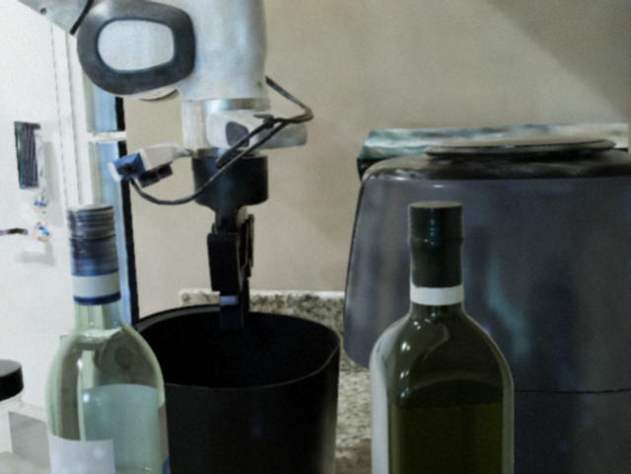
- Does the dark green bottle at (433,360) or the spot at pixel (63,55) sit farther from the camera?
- the spot at pixel (63,55)
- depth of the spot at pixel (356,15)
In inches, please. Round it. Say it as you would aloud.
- forty-one inches
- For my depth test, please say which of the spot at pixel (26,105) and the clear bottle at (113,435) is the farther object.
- the spot at pixel (26,105)
